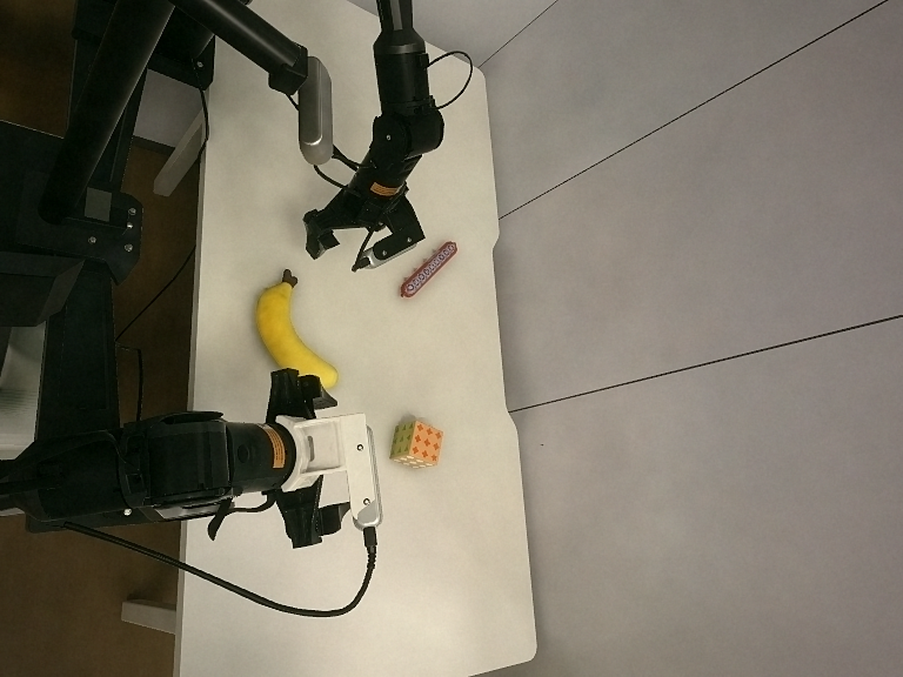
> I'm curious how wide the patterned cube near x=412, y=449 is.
about 7.6 cm
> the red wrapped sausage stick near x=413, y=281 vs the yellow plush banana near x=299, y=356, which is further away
the red wrapped sausage stick
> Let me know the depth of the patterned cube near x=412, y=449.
about 98.3 cm
